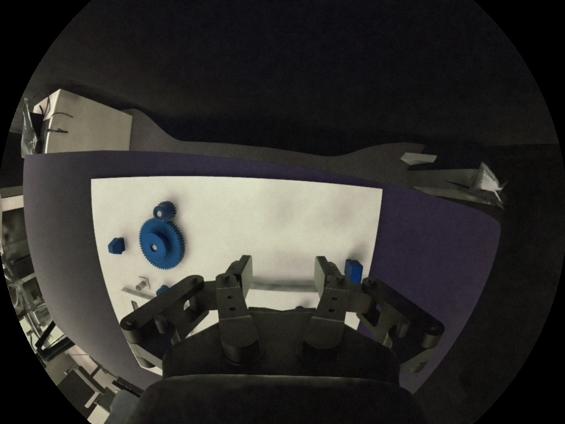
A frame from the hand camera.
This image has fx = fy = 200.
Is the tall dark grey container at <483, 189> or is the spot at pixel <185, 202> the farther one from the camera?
Probably the tall dark grey container at <483, 189>.

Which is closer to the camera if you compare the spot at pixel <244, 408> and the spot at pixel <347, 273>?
the spot at pixel <244, 408>

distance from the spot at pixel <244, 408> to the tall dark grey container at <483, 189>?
approx 940 mm

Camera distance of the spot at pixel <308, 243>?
Around 198 mm.

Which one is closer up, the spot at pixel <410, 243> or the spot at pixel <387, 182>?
The nearer one is the spot at pixel <410, 243>.

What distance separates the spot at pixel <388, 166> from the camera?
The spot at pixel <388, 166> sits about 1009 mm away.

